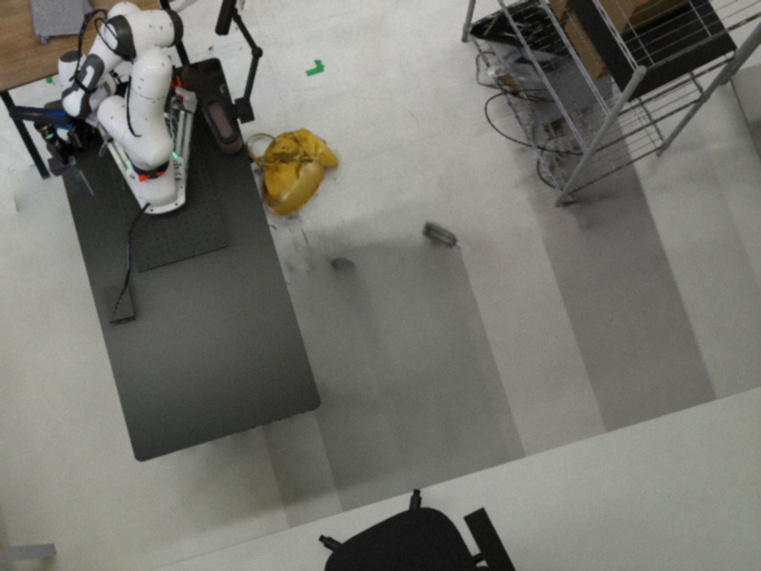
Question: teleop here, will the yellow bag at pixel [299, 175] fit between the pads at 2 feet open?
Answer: Yep.

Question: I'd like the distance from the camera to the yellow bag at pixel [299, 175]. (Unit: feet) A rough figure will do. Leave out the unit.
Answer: 14

